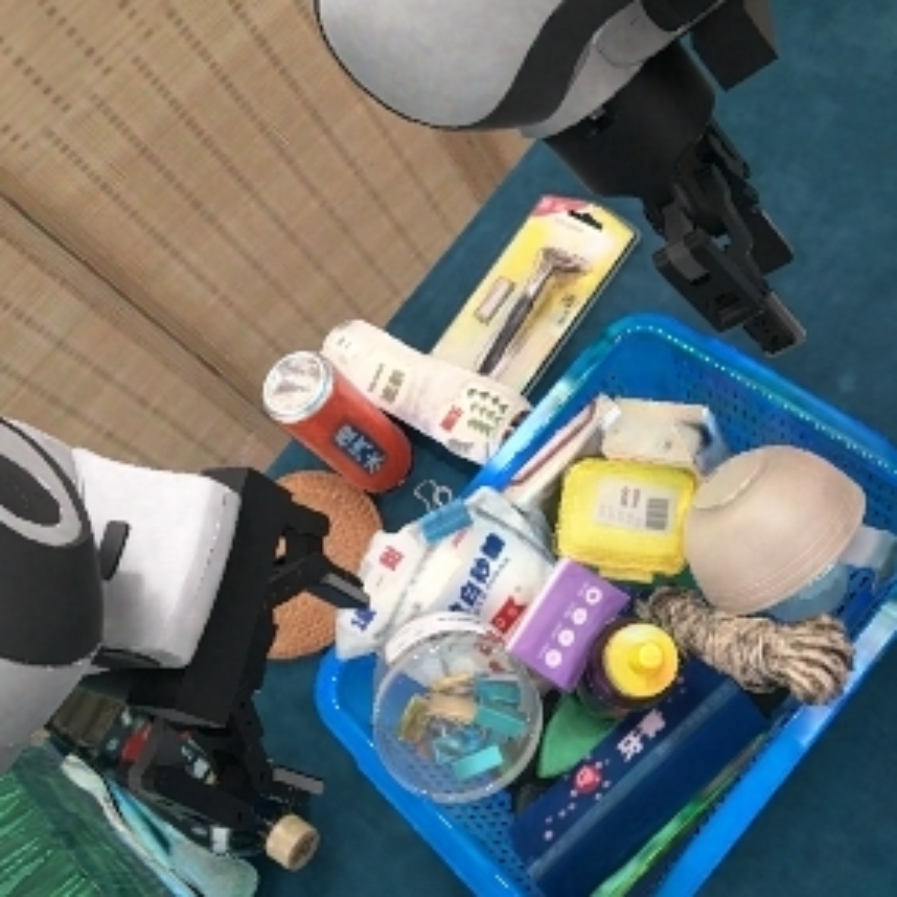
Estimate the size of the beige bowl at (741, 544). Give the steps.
True size ≈ 10.4 cm
Edge pixels: (701, 589), (827, 462)
Apparent size = √((827 - 701)² + (589 - 462)²) = 179 px
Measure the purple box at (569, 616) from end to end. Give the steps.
True size ≈ 6.7 cm
Edge pixels: (535, 670), (597, 574)
Apparent size = √((597 - 535)² + (670 - 574)²) = 114 px
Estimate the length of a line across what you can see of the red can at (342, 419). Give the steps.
True size ≈ 5.6 cm
Edge pixels: (312, 451), (366, 396)
Apparent size = √((366 - 312)² + (451 - 396)²) = 77 px
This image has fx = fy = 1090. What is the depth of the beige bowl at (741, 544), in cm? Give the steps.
Distance = focal length × true size / apparent size = 1090 × 10.4 / 179 = 63.3 cm
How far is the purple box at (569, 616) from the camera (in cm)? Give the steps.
Distance = focal length × true size / apparent size = 1090 × 6.7 / 114 = 64.1 cm
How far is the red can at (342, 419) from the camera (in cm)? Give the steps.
Distance = focal length × true size / apparent size = 1090 × 5.6 / 77 = 79.3 cm
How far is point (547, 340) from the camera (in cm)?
86.9
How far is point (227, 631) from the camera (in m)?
0.386
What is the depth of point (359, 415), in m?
0.786
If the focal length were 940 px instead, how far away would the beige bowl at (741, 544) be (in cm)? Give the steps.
Distance = focal length × true size / apparent size = 940 × 10.4 / 179 = 54.6 cm
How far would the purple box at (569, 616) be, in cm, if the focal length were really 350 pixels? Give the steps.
Distance = focal length × true size / apparent size = 350 × 6.7 / 114 = 20.6 cm
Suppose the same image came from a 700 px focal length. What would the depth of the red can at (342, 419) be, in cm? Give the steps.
Distance = focal length × true size / apparent size = 700 × 5.6 / 77 = 50.9 cm
